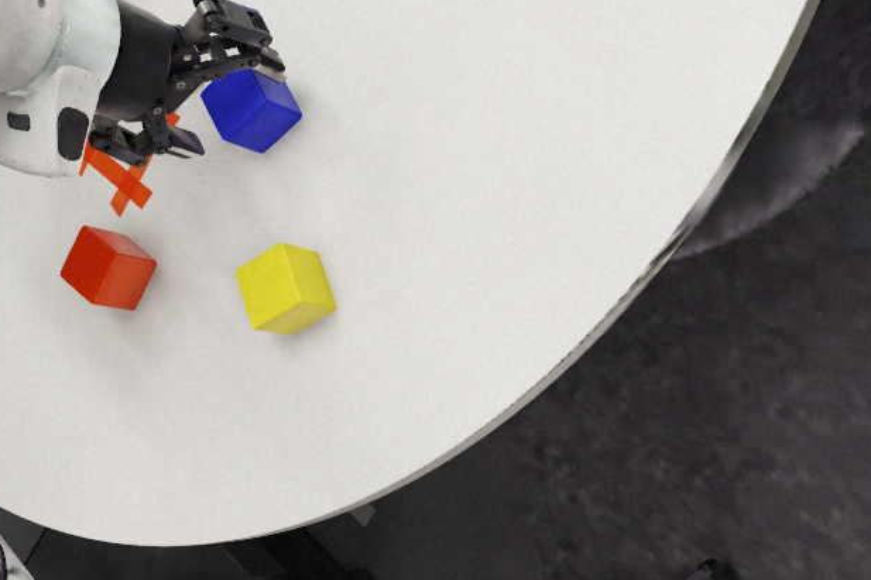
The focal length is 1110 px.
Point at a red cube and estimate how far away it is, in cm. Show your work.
Location: (99, 258)
Endpoints: (70, 250), (146, 288)
Span in the image = sqrt((146 - 70)^2 + (288 - 250)^2) = 85 px
Actual span ≈ 6.9 cm
Distance = focal length * actual span / span in the image = 1110 * 6.9 / 85 = 90.1 cm
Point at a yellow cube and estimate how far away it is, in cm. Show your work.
Location: (284, 290)
Endpoints: (244, 302), (326, 275)
Span in the image = sqrt((326 - 244)^2 + (302 - 275)^2) = 86 px
Actual span ≈ 6.6 cm
Distance = focal length * actual span / span in the image = 1110 * 6.6 / 86 = 85.2 cm
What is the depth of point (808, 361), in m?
1.35
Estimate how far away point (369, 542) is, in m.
1.70
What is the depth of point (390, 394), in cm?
81.6
